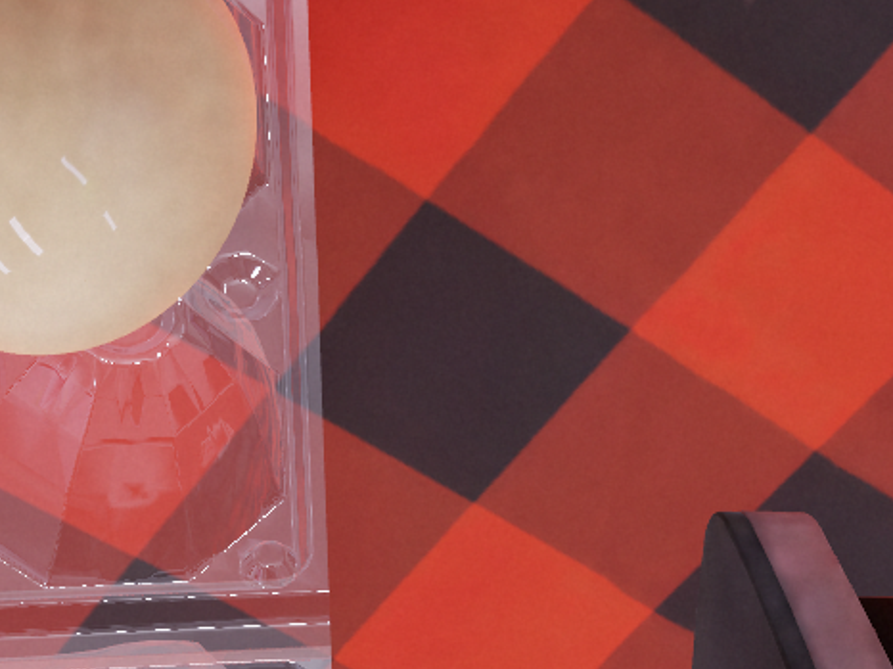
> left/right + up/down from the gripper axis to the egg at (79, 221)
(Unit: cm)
left: 2.4, then up: 1.3
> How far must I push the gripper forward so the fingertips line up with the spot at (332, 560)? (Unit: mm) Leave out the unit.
109
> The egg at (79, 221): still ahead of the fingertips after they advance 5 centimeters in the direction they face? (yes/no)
no
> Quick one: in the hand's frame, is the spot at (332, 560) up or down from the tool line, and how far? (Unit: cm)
down: 8.4
